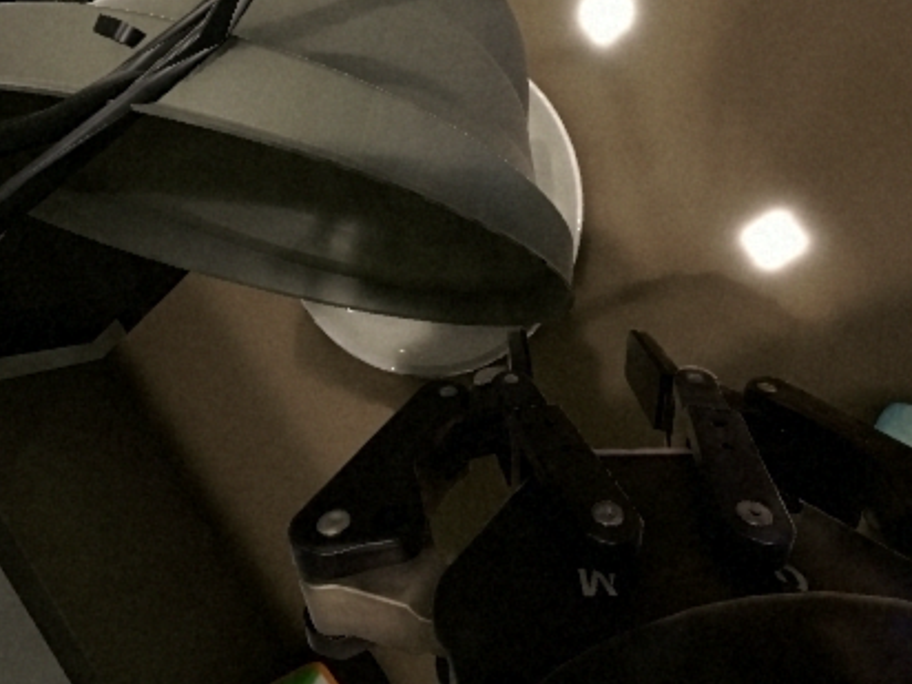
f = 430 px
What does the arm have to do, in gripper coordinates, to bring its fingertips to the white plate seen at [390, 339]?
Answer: left: 10.3 cm; down: 4.3 cm; forward: 10.7 cm
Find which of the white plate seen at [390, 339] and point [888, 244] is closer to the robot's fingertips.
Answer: the white plate seen at [390, 339]
